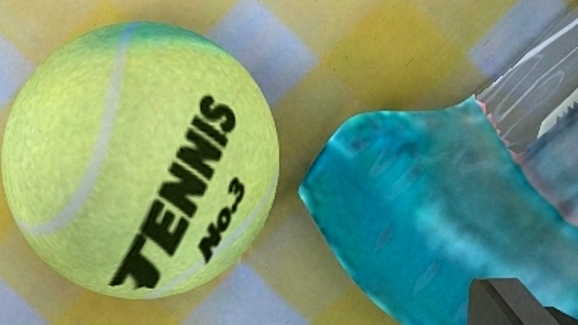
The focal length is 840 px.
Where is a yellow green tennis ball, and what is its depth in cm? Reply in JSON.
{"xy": [108, 179], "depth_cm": 17.1}
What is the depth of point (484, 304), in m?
0.135
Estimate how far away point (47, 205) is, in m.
0.177
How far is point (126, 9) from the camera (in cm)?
23.0
